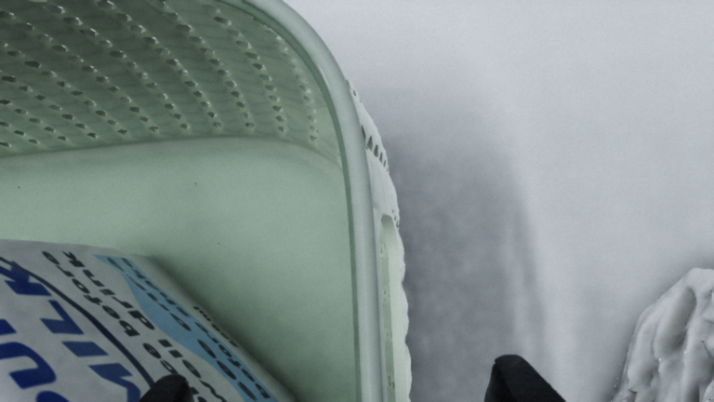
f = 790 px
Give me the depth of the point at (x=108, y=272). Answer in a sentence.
The point at (x=108, y=272) has a depth from the camera of 18.2 cm.
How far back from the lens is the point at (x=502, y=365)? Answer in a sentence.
Measured from the camera, the point at (x=502, y=365) is 11.5 cm away.
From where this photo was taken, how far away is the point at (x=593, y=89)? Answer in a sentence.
Measured from the camera, the point at (x=593, y=89) is 19.8 cm away.
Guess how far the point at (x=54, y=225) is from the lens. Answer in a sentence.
From the lens, the point at (x=54, y=225) is about 22.6 cm away.
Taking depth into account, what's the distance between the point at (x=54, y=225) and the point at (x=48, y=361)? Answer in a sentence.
Going straight from the point at (x=54, y=225) to the point at (x=48, y=361) covers 10.5 cm.
